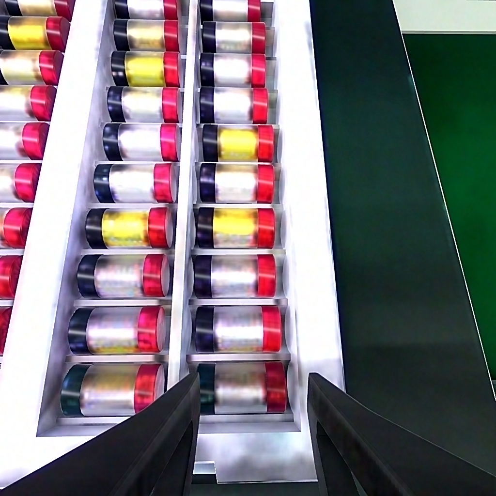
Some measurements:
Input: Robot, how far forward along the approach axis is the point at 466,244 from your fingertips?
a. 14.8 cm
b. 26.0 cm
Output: a.
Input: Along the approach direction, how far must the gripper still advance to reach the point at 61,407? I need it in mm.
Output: 9 mm
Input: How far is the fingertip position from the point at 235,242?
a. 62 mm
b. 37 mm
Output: a.
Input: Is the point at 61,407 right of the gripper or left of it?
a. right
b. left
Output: b.
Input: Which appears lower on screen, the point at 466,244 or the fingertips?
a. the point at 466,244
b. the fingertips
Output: b.
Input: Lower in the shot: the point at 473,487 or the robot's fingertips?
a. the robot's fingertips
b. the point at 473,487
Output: b.
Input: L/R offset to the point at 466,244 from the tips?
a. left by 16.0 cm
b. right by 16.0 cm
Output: b.
